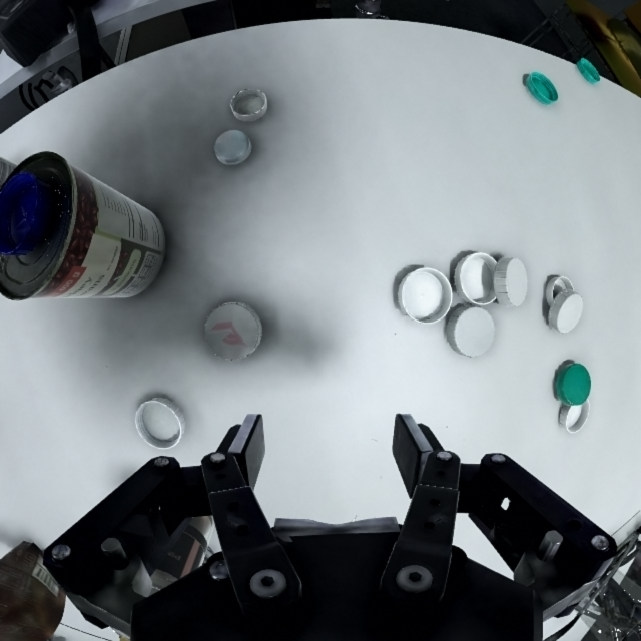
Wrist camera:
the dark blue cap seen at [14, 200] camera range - 9.7 centimetres.
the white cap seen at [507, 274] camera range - 20.3 centimetres.
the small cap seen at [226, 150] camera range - 19.8 centimetres.
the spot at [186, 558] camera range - 15.7 centimetres.
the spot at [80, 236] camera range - 11.0 centimetres.
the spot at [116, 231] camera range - 14.0 centimetres.
